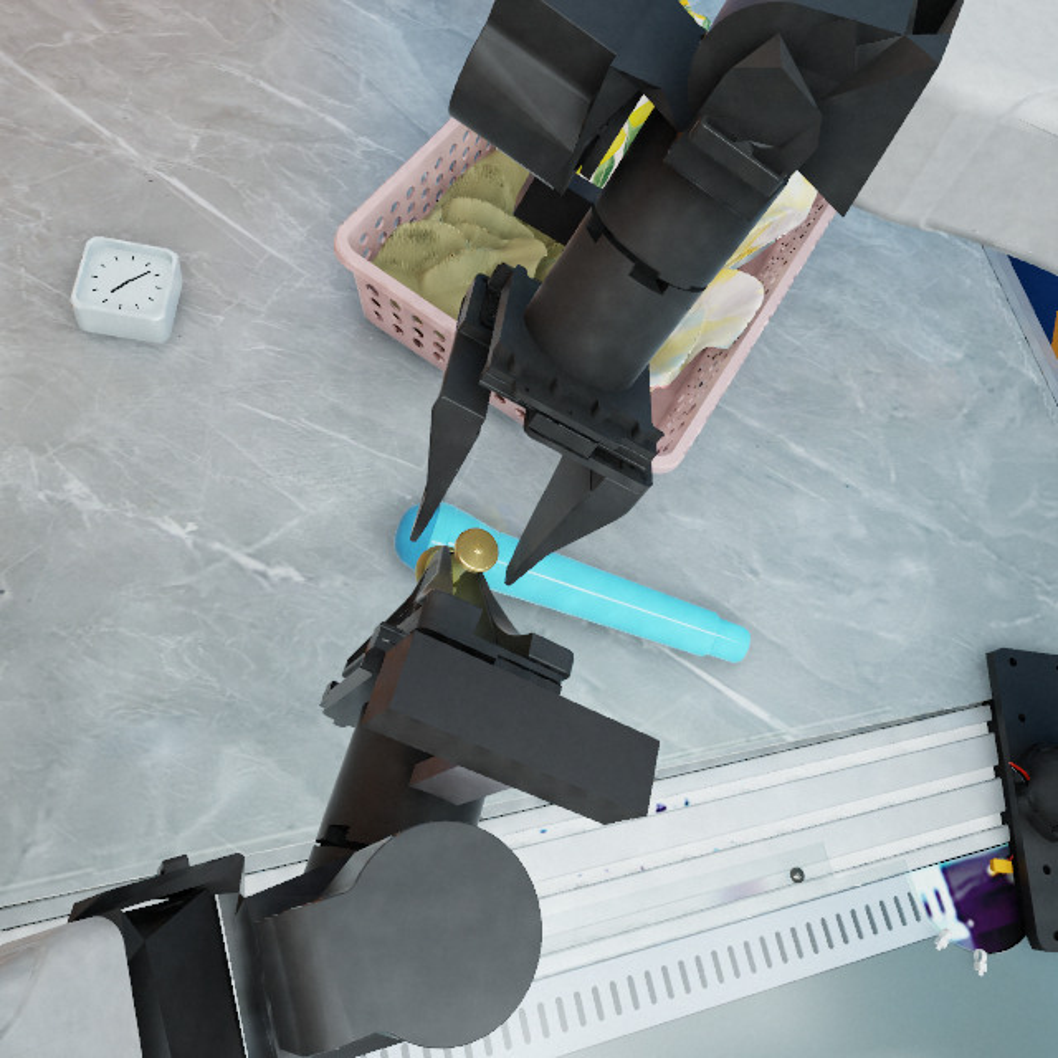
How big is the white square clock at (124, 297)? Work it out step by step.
Physical span ≈ 6.2 cm
Edge pixels: (117, 337), (134, 243)
Apparent span = √((134 - 117)² + (337 - 243)²) = 96 px
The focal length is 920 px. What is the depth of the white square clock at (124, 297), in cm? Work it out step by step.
Depth = focal length × physical span / apparent span = 920 × 6.2 / 96 = 59.4 cm
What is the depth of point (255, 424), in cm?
59.9
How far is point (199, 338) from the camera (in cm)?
61.2
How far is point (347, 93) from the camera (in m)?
0.725
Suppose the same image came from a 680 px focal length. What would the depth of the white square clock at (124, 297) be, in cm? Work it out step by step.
Depth = focal length × physical span / apparent span = 680 × 6.2 / 96 = 43.9 cm
